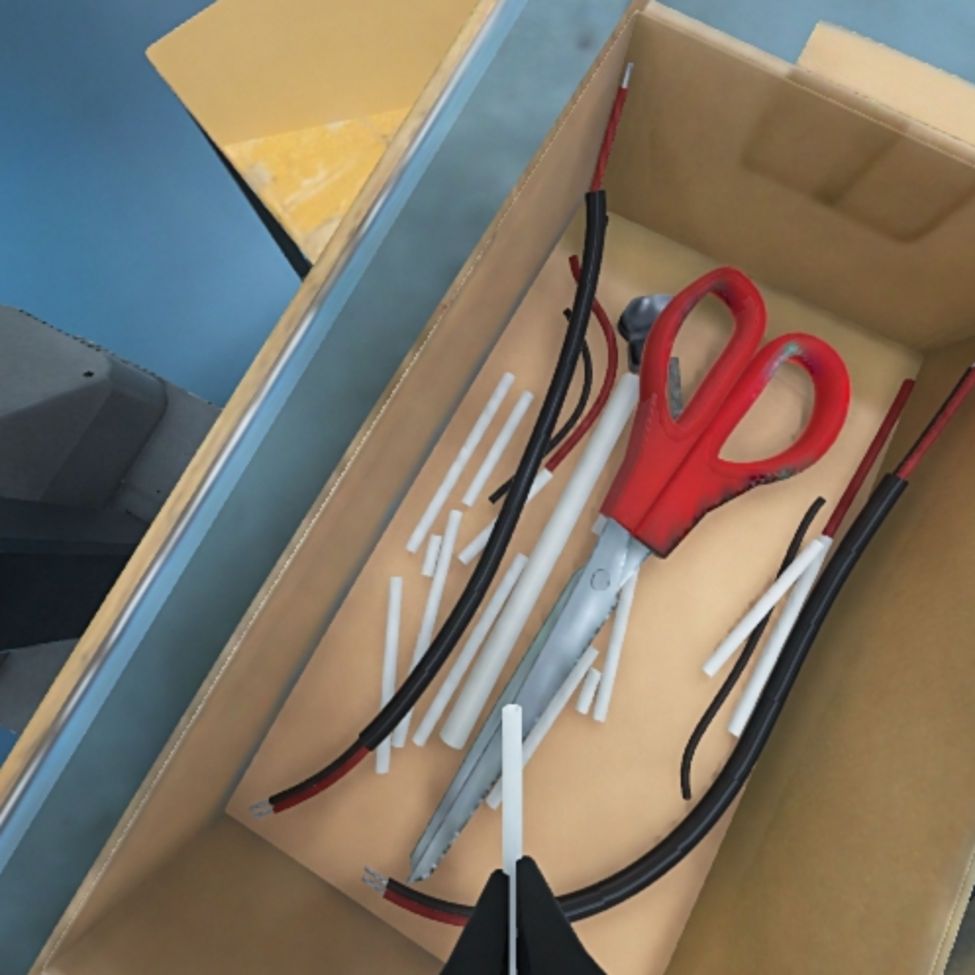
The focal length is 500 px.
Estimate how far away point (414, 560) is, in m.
0.146
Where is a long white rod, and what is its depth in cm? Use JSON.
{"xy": [477, 679], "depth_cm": 13.4}
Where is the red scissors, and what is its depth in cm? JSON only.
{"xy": [667, 473], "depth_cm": 13.5}
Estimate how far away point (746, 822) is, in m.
0.130
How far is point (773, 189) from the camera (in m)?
0.132
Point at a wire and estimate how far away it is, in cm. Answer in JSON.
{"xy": [583, 310], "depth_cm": 14.7}
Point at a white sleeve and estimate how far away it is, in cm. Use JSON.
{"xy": [461, 461], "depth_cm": 14.8}
